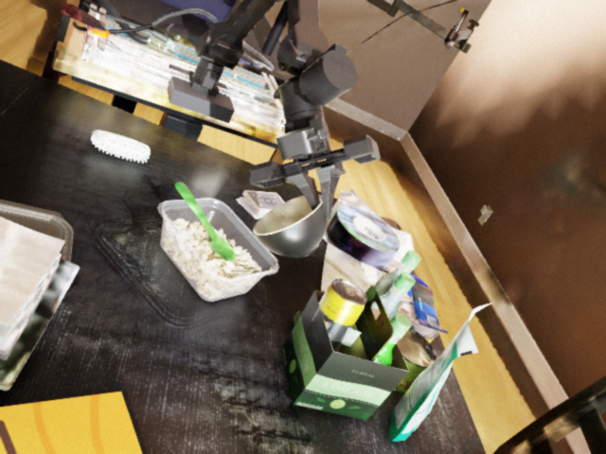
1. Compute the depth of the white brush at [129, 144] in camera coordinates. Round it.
104 centimetres
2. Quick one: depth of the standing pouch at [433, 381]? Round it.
74 centimetres
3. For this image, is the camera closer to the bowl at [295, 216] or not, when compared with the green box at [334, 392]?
no
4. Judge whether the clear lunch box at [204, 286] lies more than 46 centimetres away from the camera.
yes
